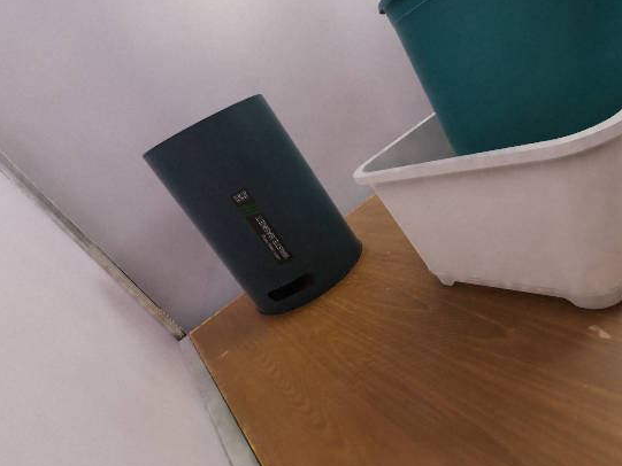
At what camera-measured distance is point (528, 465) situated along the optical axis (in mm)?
197

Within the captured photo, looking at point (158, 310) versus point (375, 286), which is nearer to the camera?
point (375, 286)

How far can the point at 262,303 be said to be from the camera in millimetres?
619

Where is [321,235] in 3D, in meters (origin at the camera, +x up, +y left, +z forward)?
(-0.010, -0.025, 0.582)

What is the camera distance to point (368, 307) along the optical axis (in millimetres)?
477

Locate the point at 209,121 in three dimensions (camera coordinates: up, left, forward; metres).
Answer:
(0.134, 0.113, 0.525)

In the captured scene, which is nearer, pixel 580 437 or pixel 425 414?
pixel 580 437

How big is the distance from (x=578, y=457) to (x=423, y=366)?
156 mm

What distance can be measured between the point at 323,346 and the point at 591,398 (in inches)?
12.20

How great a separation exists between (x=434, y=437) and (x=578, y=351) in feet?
0.44

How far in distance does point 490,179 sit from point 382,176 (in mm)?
109

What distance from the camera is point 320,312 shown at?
0.54m

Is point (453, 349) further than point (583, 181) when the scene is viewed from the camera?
Yes

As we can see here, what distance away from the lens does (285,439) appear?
358 mm

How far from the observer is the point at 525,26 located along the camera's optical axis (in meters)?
0.26

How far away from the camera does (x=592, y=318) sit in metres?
0.26

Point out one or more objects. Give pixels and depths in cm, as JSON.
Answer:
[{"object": "white plastic tub", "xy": [608, 200], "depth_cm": 20.7}]

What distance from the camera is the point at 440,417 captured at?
269 millimetres
